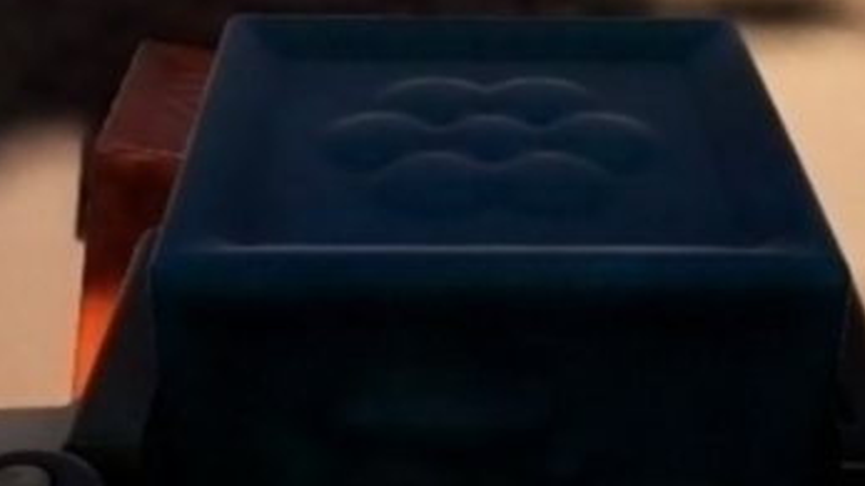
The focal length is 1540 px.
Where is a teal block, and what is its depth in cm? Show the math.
Pixel: (547, 332)
Endpoints: (160, 391), (834, 391)
Size in the image = 834 - 160 = 674 px
Physical size ≈ 5.3 cm
Distance = focal length · physical size / size in the image = 1540 · 5.3 / 674 = 12.1 cm
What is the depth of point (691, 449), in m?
0.126
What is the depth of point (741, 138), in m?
0.139
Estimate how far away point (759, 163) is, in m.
0.133
